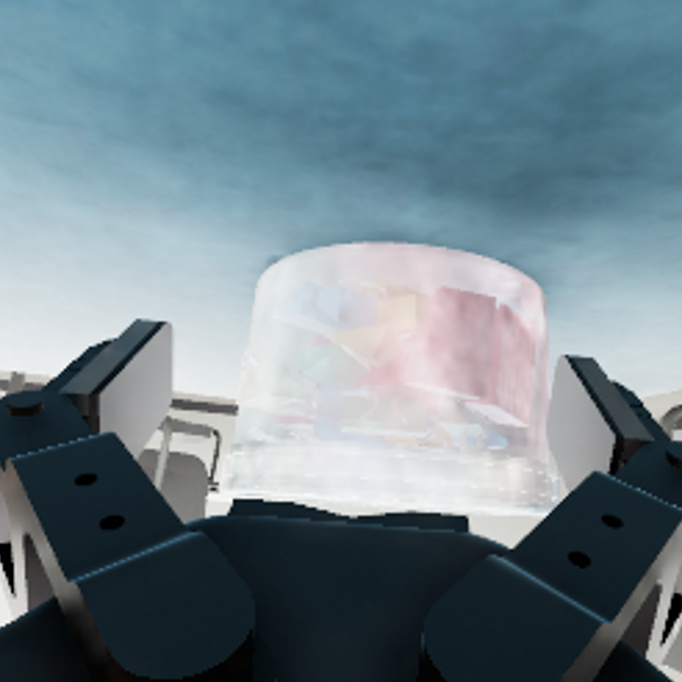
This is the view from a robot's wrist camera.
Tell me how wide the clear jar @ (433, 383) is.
The clear jar @ (433, 383): about 5.2 cm.

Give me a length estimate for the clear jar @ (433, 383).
Somewhere around 8.7 cm.

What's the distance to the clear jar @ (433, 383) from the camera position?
The clear jar @ (433, 383) sits about 16.2 cm away.

